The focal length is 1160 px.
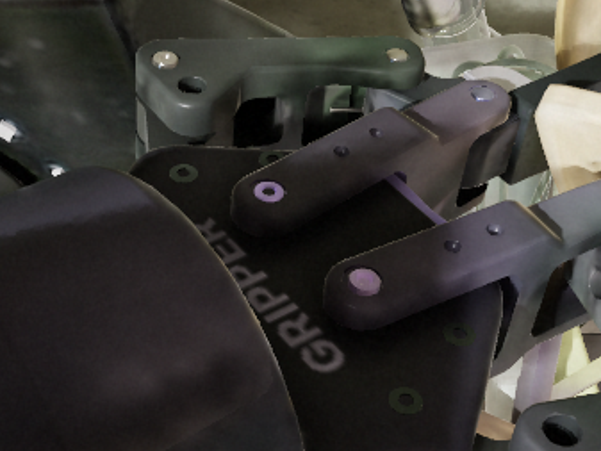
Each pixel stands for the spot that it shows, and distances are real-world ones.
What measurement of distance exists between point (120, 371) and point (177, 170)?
0.07m

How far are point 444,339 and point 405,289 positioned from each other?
10 millimetres

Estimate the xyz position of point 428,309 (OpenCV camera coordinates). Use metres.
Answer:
(0.021, 0.014, 0.191)

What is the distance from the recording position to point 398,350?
184 millimetres

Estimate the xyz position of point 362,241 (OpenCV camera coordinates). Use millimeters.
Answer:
(11, 3, 201)

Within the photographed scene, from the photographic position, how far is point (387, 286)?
18.4 centimetres

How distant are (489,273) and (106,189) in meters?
0.07

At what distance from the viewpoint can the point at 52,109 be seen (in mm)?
276

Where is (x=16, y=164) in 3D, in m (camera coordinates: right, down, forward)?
(-0.074, -0.016, 0.300)

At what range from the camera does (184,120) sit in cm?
22.3

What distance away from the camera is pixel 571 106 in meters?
0.23

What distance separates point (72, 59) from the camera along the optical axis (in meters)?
0.26

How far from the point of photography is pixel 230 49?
236mm

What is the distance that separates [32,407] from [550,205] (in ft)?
0.34

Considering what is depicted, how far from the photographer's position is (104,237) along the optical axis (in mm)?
159

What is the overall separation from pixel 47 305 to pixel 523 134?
0.401 feet

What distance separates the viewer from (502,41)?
329mm
